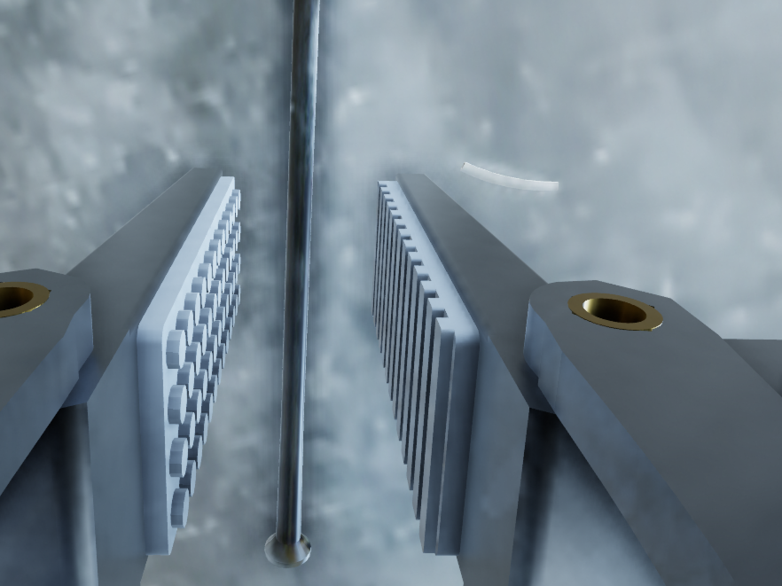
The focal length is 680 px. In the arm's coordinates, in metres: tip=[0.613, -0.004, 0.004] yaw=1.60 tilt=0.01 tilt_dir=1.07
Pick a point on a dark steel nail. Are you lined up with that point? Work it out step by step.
Dark steel nail: at (290, 555)
Spot straight below the gripper: (307, 227)
Error right in the picture ≈ -0.001 m
Error up in the picture ≈ -0.064 m
Picture right, in the arm's axes = (cos(yaw), sin(yaw)) = (cos(1.60), sin(1.60)) = (-0.029, 1.000)
Picture up, in the arm's axes = (-sin(yaw), cos(yaw)) = (-1.000, -0.029)
Move = error right × picture right + error up × picture up = -0.001 × (-0.029, 1.000) + (-0.064) × (-1.000, -0.029) = (0.064, 0.001) m
Target = tip + move = (0.613, -0.004) + (0.064, 0.001) = (0.677, -0.003) m
Distance to move = √(0.064² + 0.001²) = 0.064 m
Lined up (within 0.02 m)? 0.064 ≥ 0.02, so no
